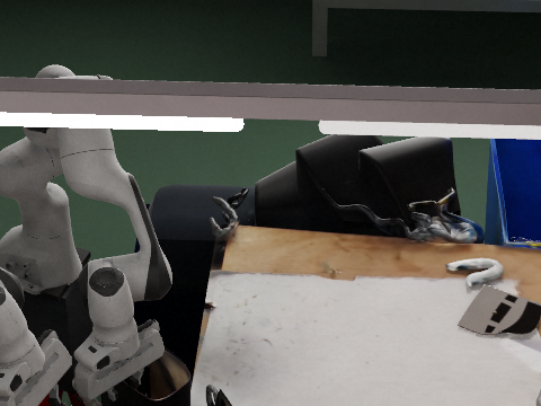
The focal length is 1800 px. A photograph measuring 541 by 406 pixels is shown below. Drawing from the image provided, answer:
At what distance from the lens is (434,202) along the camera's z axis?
438.9 cm

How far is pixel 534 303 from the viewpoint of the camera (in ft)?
13.665

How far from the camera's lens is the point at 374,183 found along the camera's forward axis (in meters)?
4.405

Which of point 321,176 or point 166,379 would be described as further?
point 321,176

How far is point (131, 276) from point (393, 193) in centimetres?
100.3

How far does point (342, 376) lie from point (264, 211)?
0.647m

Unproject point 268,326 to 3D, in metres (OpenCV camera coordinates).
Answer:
(-0.004, 0.282, 4.119)

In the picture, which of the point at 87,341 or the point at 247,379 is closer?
the point at 87,341

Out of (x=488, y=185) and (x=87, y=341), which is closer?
(x=87, y=341)

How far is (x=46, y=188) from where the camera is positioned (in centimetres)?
402.0

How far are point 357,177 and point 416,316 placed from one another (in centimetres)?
45.5

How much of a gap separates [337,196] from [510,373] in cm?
68.2

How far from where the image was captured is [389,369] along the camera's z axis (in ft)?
13.160

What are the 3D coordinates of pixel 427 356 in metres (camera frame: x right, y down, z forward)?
(0.353, 0.345, 4.040)

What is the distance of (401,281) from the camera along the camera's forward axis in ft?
13.890

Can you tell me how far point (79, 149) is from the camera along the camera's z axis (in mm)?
3586

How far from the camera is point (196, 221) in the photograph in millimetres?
4591

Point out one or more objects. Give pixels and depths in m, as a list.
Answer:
- flat grey black panel (502, 311): 4.140 m
- black bag (406, 192): 4.388 m
- white curved tube (475, 263): 4.259 m
